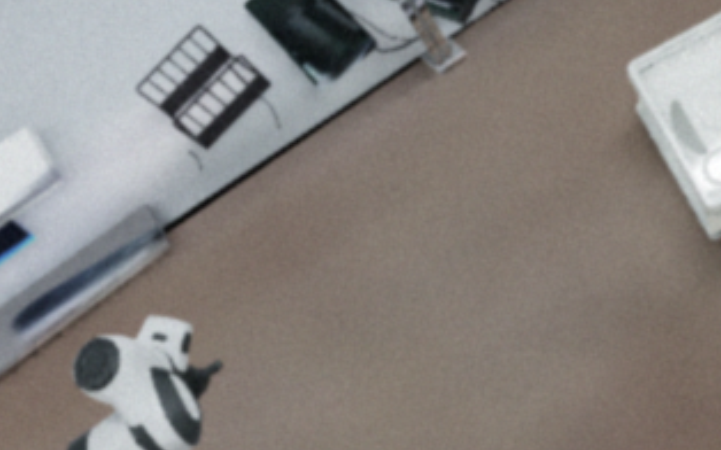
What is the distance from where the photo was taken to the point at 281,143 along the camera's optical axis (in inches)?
98.80

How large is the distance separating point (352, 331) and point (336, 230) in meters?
0.198

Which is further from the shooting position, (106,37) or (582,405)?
(106,37)

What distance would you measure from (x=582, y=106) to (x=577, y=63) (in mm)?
85

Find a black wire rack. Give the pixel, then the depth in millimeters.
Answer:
(175,102), 2557 millimeters

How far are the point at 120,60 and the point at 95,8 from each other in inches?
5.38

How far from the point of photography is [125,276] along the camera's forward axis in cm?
250.3

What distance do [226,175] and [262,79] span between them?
201 millimetres

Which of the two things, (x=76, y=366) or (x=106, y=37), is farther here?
(x=106, y=37)

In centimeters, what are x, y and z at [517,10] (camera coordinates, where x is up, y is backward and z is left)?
(40.4, -243.0, -29.7)

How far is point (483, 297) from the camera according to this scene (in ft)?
7.647

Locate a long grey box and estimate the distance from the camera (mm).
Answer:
(1, 336), 2550 mm

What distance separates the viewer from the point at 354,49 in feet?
8.078

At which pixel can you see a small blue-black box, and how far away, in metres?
[12,230], 2.591 metres

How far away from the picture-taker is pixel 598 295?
2274 millimetres

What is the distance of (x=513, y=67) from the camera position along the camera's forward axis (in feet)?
7.922

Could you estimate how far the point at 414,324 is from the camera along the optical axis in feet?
7.727

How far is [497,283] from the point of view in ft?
7.643

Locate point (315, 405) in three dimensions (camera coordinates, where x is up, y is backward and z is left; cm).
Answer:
(-33.4, -237.3, 8.3)
